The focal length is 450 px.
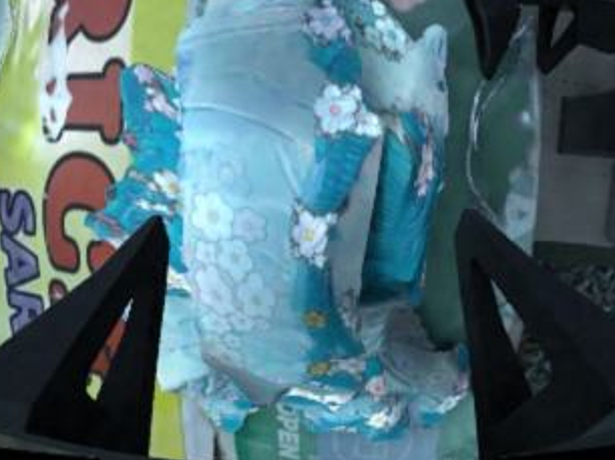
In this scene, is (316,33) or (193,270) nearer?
(316,33)

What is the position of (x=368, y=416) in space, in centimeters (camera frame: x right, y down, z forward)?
(5.0, 15.3, 34.1)

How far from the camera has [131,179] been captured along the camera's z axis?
0.893 feet

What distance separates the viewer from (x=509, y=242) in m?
0.106

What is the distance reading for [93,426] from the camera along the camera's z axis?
3.21 inches

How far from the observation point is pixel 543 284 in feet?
0.292

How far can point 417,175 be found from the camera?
19.5 cm

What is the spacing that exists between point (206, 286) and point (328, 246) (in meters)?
0.067

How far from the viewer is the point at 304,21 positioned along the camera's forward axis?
0.635 feet

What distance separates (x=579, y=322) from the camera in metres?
0.077

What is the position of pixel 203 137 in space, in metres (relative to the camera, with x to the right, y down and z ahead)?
(-0.048, -0.043, 0.201)

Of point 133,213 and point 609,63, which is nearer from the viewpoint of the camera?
point 133,213

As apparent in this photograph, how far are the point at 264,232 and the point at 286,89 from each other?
0.217ft

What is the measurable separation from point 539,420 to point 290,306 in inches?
5.70

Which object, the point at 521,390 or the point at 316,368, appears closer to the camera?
the point at 521,390

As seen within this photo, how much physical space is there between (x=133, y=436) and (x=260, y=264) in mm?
116

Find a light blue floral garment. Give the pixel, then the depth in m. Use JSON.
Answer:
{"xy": [270, 115], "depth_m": 0.196}

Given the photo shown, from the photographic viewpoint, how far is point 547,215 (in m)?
0.859
